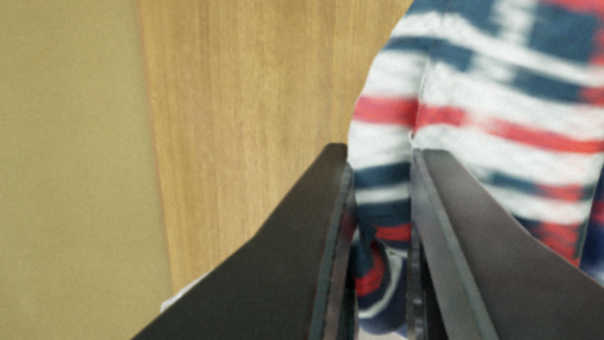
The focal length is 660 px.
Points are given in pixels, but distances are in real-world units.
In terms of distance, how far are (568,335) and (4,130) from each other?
0.55 metres

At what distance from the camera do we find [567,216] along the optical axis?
0.08 m

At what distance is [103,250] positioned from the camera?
0.64m

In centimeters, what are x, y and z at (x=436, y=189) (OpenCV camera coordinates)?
(1.5, 0.2, 7.5)

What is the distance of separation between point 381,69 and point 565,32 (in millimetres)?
24

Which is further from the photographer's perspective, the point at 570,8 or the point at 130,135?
the point at 130,135

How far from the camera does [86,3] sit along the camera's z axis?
0.54 m

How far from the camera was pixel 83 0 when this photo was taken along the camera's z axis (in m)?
0.53

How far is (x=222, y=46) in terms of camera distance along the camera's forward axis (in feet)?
1.62

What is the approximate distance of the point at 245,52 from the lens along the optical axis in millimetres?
475

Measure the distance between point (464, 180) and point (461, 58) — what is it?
17mm

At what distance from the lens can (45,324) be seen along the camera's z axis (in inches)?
24.64

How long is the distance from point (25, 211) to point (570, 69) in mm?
560

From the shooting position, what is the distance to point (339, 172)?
0.273 ft

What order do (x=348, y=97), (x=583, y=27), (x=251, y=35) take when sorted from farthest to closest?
1. (x=251, y=35)
2. (x=348, y=97)
3. (x=583, y=27)

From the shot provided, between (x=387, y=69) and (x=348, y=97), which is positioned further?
(x=348, y=97)

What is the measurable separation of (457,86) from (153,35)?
0.51 m

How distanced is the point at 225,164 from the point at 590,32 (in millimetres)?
487

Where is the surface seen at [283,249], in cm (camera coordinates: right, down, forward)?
(-0.2, 0.7, 6.2)

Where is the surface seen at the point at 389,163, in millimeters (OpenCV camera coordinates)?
(11, -1, 86)

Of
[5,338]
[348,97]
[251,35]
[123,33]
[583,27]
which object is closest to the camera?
[583,27]

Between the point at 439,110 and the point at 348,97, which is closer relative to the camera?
the point at 439,110

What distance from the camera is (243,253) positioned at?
61 mm
